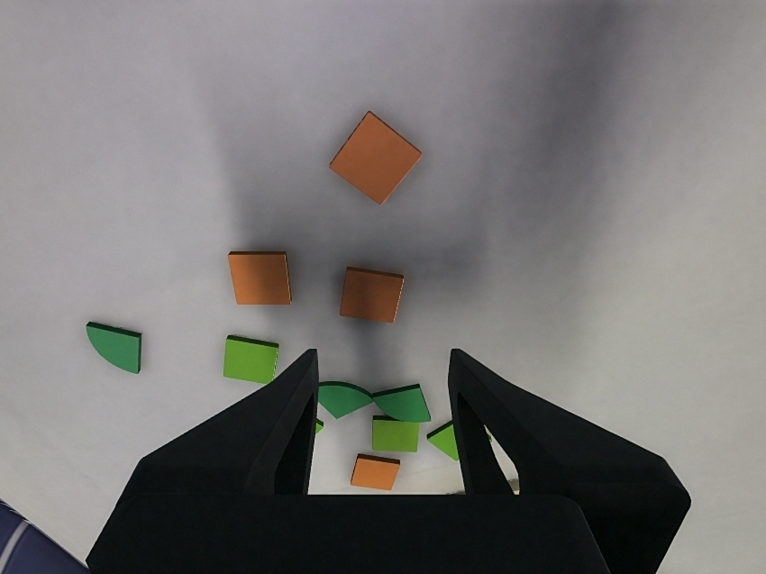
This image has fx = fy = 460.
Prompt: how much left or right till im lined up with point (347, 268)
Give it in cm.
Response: Close to 1.4 cm to the left.

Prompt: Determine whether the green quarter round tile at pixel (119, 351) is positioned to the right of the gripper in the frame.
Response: No

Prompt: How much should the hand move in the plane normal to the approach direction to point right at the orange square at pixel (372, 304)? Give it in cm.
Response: The sideways and vertical offset from the gripper's axis to the orange square at pixel (372, 304) is 0.2 cm to the left and 1.4 cm down.

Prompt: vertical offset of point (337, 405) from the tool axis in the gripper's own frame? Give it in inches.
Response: The up/down move of the end effector in its own frame that lines it up with point (337, 405) is 3.2 in down.

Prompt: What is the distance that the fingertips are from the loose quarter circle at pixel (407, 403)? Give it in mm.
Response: The fingertips are 104 mm from the loose quarter circle at pixel (407, 403).

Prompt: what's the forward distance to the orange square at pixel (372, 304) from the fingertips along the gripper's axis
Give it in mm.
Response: Approximately 63 mm.

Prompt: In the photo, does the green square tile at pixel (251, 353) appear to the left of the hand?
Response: Yes

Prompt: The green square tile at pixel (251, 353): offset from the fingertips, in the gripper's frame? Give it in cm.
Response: The TCP reaches the green square tile at pixel (251, 353) after a tool-frame translation of 6.3 cm to the left, 4.5 cm down and 6.7 cm forward.

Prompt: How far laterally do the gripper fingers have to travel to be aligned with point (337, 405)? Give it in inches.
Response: Probably 0.8 in to the left.

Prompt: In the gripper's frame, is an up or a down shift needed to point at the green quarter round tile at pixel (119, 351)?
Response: To aim directly at the green quarter round tile at pixel (119, 351), the end effector must shift, in its own frame, down.

